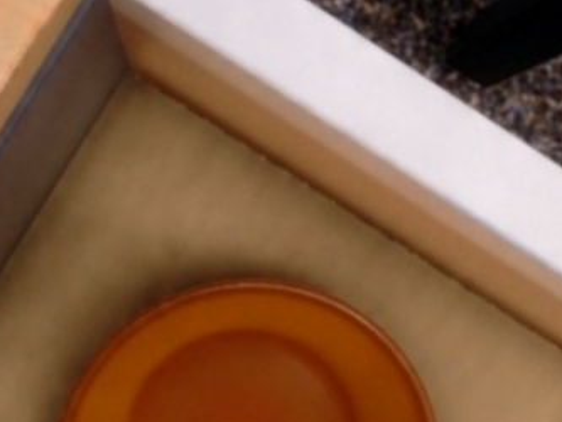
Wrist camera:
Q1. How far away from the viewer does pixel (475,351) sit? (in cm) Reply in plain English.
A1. Close to 23.1 cm.

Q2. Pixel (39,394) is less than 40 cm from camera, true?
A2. Yep.

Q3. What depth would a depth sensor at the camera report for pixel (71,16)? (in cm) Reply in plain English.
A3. Pixel (71,16) sits about 14.5 cm away.

